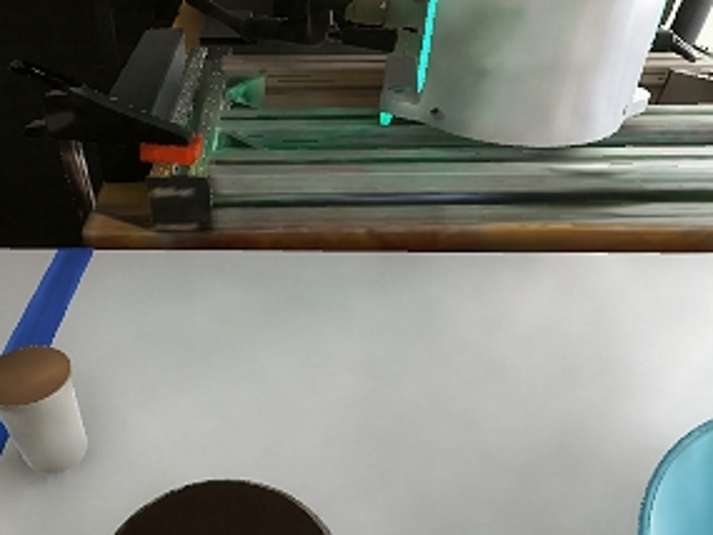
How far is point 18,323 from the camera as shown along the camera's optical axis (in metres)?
0.291

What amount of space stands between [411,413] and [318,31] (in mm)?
354

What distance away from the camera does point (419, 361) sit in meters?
0.298

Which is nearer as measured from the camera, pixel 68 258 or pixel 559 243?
pixel 68 258

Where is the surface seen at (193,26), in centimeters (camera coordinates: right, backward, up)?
(-21.9, -79.5, 29.9)

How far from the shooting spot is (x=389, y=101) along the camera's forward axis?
0.440 meters

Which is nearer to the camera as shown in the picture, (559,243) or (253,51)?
(559,243)

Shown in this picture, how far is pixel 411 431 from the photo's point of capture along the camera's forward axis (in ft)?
0.842

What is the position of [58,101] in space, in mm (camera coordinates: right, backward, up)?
(-184, -352, 98)

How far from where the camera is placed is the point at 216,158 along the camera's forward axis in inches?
15.23

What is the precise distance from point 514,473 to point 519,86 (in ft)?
0.806

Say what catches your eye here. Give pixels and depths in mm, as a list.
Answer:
- small tapered container (33, 391): 190 mm

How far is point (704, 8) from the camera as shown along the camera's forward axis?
675 millimetres

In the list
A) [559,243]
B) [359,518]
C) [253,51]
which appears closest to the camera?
[359,518]

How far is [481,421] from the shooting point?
10.51 inches

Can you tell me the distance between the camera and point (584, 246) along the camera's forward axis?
1.413 ft

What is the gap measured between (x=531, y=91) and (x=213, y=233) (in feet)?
0.699

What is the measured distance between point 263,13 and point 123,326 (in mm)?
661
